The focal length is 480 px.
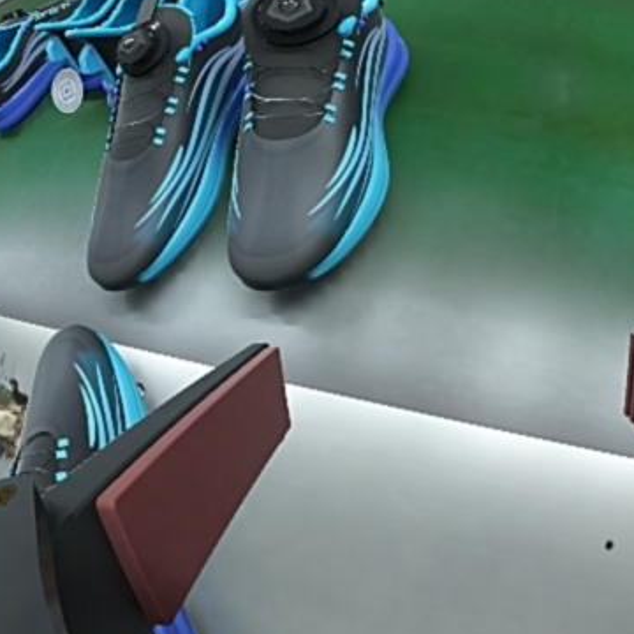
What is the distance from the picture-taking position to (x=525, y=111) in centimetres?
32.1

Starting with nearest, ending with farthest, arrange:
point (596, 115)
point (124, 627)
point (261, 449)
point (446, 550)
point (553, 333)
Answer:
point (124, 627)
point (261, 449)
point (446, 550)
point (553, 333)
point (596, 115)

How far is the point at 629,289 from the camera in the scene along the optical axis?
0.818 feet

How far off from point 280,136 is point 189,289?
124 mm

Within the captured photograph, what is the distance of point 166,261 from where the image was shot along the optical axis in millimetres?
329

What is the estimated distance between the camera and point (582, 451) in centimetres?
22.3

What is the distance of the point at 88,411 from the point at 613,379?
30.6 centimetres

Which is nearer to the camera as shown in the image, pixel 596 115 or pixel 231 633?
pixel 231 633

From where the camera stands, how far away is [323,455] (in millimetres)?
266

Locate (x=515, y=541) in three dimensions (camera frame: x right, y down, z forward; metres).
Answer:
(0.100, 0.117, 0.217)

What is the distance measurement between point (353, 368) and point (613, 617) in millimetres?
206

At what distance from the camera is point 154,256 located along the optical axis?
0.32 meters

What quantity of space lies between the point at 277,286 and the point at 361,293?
0.177 ft

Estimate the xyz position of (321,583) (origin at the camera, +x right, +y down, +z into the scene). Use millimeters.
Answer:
(-4, 145, 240)

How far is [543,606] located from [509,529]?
0.05 meters

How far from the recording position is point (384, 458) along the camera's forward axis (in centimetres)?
25.5

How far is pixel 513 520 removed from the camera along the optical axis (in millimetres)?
222

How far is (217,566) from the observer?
262 millimetres

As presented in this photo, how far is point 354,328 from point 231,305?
3.46 inches

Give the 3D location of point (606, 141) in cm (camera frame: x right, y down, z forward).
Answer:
(19.8, -13.8, 29.4)

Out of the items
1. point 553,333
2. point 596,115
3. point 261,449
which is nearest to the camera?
point 261,449

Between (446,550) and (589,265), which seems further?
(589,265)

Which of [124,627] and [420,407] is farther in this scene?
[420,407]
